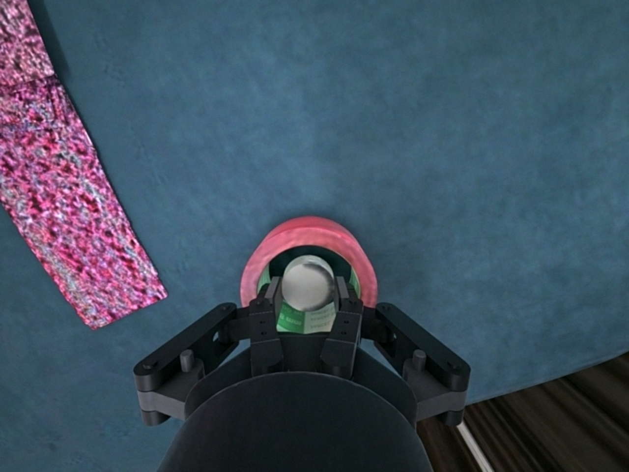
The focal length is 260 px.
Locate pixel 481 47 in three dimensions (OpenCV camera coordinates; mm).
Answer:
(125, -140, 193)

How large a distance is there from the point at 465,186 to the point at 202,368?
0.745ft

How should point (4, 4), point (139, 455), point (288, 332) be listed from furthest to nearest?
1. point (139, 455)
2. point (4, 4)
3. point (288, 332)

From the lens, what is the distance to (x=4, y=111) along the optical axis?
0.197 m

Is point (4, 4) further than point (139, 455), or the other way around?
point (139, 455)

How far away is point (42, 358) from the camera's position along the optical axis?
0.847 ft

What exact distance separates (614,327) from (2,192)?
1.851ft

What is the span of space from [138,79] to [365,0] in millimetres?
179

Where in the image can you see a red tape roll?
[258,275]

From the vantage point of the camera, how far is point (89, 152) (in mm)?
208

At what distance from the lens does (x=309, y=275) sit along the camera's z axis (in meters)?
0.192

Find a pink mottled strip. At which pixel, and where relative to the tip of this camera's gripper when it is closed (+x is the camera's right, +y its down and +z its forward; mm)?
[12, 107], offset (-224, -139, 2)

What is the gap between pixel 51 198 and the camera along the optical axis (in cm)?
21.7

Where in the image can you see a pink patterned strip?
[38,168]

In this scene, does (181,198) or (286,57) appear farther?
(181,198)

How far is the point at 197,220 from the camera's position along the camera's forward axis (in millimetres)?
225

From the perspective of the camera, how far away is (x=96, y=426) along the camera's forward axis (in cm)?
27.9

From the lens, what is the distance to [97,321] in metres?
0.246

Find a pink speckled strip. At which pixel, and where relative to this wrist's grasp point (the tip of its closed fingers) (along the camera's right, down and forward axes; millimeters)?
[88, 234], offset (-191, -43, 31)

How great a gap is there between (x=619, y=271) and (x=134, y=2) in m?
0.456

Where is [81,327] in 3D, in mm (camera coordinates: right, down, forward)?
(-225, 88, 250)
